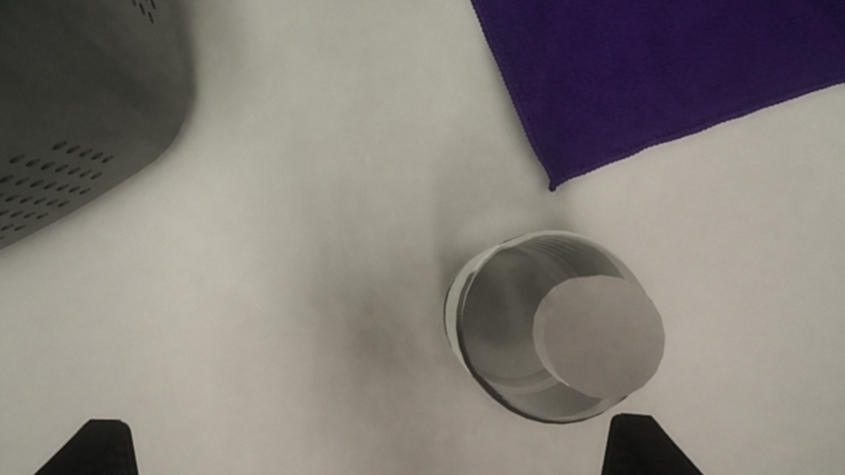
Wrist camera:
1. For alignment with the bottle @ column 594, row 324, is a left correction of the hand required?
no
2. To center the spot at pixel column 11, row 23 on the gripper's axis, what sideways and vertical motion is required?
left by 0.092 m / up by 0.044 m
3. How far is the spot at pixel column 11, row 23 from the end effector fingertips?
0.142 m
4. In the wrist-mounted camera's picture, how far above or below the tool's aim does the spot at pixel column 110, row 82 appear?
up by 0.011 m
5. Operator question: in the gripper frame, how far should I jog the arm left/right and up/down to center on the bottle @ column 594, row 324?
right by 0.053 m / down by 0.023 m
